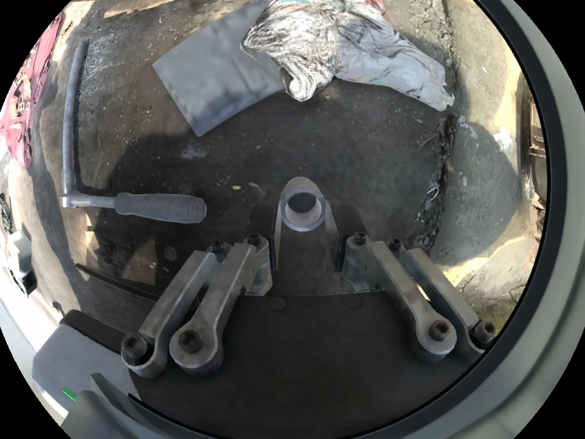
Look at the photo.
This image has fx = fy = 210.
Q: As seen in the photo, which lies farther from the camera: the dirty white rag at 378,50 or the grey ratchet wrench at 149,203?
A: the grey ratchet wrench
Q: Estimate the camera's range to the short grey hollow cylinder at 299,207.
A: 14.5 cm
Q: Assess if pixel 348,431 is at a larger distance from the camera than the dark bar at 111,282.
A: no
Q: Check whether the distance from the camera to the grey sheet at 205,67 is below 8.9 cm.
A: no
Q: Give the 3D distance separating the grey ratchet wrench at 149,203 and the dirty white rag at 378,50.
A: 30.4 cm
